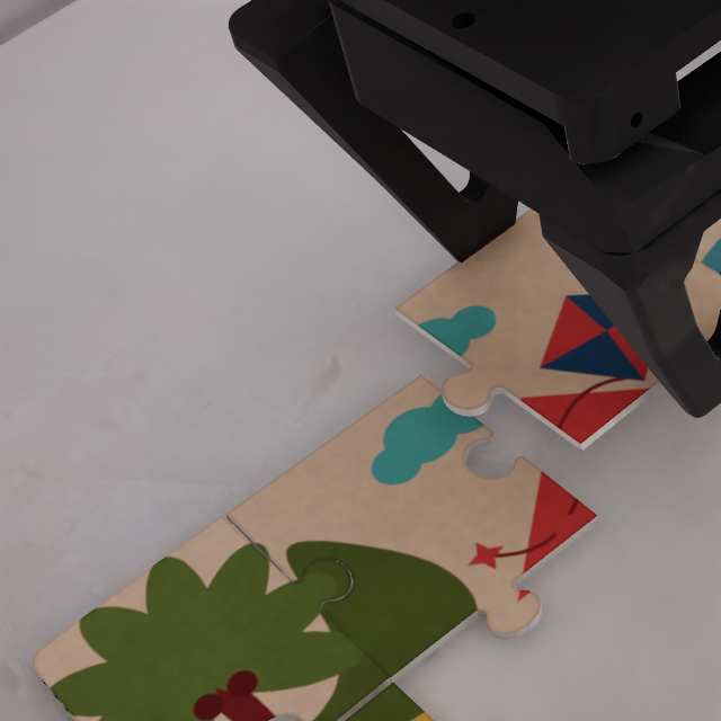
The distance between the lens and the surface at column 419, row 28 is 0.29 m.
A string stretched from the surface at column 468, row 138 to the surface at column 493, row 103 would measure 0.01 m.
The distance between the lens and the surface at column 468, row 138 is 0.31 m.
The z-distance from the camera to the surface at column 652, row 105 is 0.28 m.
Along the camera's viewing axis, the surface at column 423, row 26 is 0.29 m out.
Depth comparison of the surface at column 493, row 103 and the surface at column 274, row 0: the farther is the surface at column 274, row 0.
Measured in 3D, the distance from the surface at column 423, row 26 to the surface at column 274, row 0 is 0.07 m.
